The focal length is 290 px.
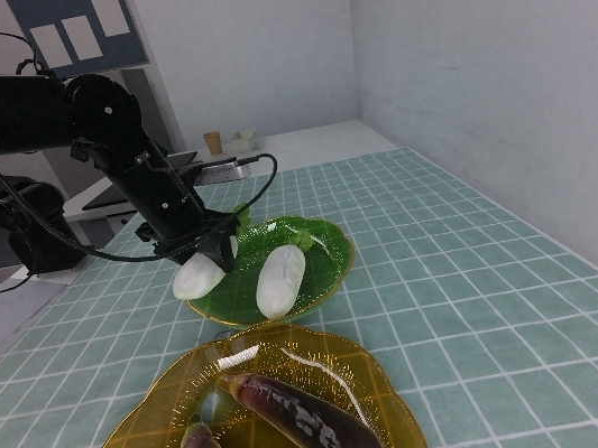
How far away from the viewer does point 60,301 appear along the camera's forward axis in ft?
1.630

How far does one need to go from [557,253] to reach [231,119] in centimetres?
140.5

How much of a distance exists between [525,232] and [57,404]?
2.126 feet

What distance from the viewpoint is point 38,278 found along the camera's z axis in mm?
588

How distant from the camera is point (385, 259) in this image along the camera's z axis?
44.5 centimetres

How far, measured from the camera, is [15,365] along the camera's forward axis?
38.6 centimetres

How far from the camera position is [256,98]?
56.79 inches

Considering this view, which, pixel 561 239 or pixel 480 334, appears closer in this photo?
pixel 480 334

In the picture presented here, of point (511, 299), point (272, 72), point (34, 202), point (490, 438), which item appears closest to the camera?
point (490, 438)

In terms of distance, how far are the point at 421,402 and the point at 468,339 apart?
0.089 m

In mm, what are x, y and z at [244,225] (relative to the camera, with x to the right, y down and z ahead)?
(-88, 2, 474)

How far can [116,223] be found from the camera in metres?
1.041

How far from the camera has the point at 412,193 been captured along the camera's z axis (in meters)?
0.618

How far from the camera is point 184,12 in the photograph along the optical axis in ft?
4.151

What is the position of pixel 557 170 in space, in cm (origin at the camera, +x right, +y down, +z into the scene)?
(36.0, -7.5, 40.9)

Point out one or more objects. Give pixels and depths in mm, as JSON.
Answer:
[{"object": "white radish", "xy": [199, 282], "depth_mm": 362}]

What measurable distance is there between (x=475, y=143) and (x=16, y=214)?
33.10 inches

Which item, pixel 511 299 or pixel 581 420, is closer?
pixel 581 420
